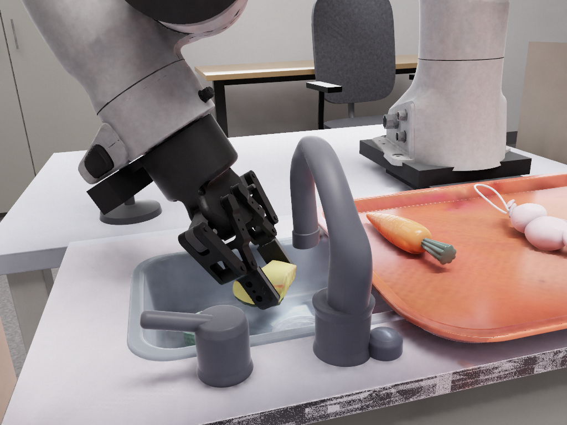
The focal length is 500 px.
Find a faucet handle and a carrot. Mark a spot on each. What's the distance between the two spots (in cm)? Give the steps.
Faucet handle: pixel (234, 366), depth ≈ 32.5 cm
Carrot: pixel (413, 234), depth ≈ 47.4 cm
Offset in the image plane ≈ 17.3 cm
Depth offset = 47.4 - 32.5 = 14.9 cm
Straight-line distance = √(offset in the image plane² + depth offset²) = √(17.3² + 14.9²) = 22.8 cm
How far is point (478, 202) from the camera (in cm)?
62.0
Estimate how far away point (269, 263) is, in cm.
49.1
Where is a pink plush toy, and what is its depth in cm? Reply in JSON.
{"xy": [538, 231], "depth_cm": 48.3}
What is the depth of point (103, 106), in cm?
39.9
